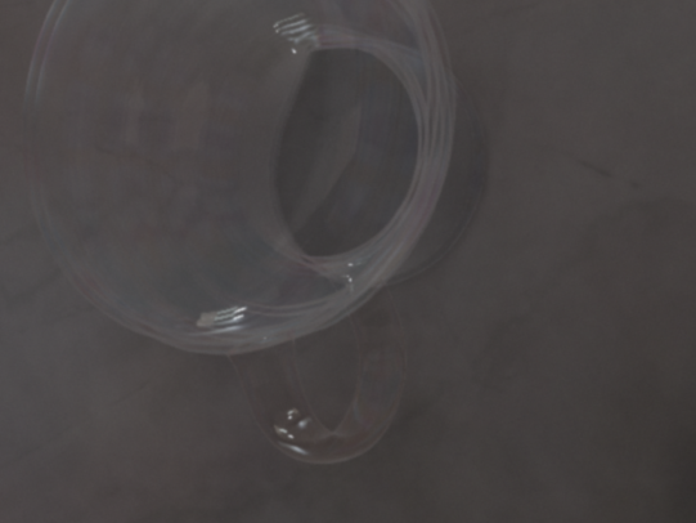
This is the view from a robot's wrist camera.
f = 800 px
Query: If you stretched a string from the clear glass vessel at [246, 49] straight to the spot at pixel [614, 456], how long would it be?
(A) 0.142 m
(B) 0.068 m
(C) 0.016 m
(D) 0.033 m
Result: A
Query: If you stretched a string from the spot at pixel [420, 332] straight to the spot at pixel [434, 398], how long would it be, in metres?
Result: 0.020 m.
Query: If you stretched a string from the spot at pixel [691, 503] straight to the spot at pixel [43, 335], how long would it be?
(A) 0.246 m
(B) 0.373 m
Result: A
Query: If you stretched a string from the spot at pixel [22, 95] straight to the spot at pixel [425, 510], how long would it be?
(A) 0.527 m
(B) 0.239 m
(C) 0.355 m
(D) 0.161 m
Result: B
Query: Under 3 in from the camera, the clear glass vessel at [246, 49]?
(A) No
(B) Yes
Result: A
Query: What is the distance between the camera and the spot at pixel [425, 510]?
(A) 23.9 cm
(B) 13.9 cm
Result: A
